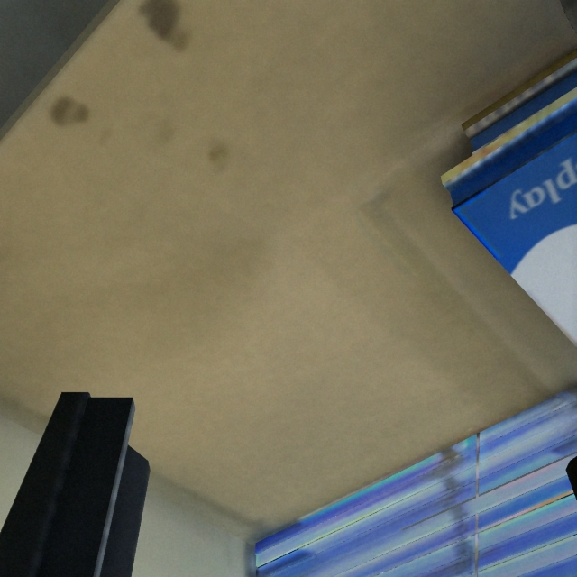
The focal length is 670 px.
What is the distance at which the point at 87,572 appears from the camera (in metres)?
0.090

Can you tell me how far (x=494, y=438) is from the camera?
313 millimetres

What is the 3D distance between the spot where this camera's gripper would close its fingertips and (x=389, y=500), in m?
0.231

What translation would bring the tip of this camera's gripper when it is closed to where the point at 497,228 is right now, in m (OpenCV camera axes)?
(0.049, -0.034, 0.068)

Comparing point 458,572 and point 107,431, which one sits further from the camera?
point 458,572

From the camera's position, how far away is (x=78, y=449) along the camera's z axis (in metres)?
0.105

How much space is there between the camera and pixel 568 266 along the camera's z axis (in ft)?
0.685

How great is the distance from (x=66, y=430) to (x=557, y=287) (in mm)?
165

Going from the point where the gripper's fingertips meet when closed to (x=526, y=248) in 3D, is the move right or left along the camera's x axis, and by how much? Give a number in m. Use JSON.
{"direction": "right", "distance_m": 0.059}

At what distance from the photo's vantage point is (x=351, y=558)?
1.106 feet

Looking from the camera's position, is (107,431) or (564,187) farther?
(564,187)

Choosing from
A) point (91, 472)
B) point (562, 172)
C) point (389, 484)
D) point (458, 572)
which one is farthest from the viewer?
point (389, 484)

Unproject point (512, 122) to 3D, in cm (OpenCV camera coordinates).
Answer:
(6.7, -5.0, 20.0)

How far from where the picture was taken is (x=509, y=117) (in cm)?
20.2

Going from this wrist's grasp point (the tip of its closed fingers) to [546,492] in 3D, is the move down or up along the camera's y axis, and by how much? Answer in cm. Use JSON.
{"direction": "down", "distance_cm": 6.9}

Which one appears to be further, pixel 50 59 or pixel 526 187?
pixel 50 59

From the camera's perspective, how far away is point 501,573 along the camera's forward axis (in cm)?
27.5

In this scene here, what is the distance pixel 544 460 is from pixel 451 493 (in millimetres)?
49

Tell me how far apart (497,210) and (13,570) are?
155mm

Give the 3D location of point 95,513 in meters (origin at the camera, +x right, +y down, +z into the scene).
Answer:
(-0.028, 0.032, 0.097)

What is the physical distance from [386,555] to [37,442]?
6.95 inches

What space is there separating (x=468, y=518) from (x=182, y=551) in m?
0.153

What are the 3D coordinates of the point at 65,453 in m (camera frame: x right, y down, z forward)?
(-0.034, 0.025, 0.103)

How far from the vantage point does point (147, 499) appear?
356 millimetres

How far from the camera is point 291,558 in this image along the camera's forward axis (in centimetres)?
36.9

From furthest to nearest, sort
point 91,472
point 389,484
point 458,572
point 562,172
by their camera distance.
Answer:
point 389,484 > point 458,572 > point 562,172 > point 91,472
